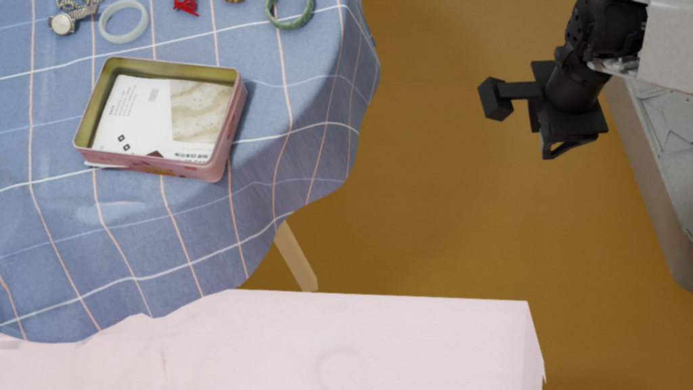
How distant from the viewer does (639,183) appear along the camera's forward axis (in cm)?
191.5

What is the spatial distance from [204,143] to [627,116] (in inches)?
33.65

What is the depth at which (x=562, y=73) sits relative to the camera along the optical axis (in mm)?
1113

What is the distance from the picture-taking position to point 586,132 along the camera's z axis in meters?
1.157

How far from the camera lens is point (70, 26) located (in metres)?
1.524

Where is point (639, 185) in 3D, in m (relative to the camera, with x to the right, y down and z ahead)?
(0.544, -0.018, 1.918)

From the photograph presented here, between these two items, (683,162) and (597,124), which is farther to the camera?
(683,162)

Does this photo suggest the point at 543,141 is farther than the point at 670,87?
Yes

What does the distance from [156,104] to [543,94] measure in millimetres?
557

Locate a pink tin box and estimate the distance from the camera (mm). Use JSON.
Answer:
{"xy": [232, 116], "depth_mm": 1382}

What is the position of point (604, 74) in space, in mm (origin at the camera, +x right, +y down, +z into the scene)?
(279, -131, 1116)

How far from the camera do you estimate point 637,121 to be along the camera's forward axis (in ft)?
5.930

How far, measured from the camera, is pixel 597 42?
1.053m

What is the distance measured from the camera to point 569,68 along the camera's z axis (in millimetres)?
1104

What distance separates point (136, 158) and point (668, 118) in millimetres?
934

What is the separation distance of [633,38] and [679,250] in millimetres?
775

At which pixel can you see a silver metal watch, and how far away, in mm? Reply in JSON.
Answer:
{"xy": [64, 27], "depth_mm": 1524}

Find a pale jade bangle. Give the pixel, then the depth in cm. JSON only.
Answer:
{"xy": [130, 36], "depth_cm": 149.4}

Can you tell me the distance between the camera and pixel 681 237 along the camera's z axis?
169.4 cm

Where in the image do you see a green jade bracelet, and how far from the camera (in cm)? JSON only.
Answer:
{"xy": [284, 25], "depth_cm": 145.0}

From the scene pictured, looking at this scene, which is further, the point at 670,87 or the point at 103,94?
the point at 103,94
